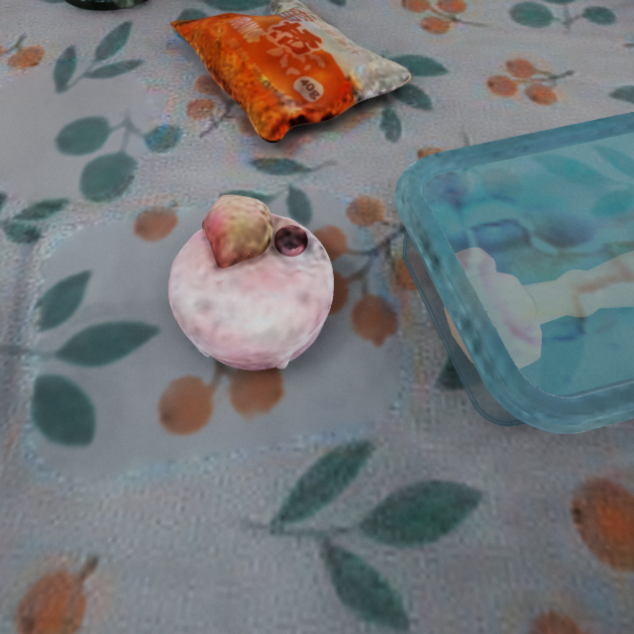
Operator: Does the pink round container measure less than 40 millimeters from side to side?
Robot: No.
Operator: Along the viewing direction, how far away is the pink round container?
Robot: 159 millimeters.
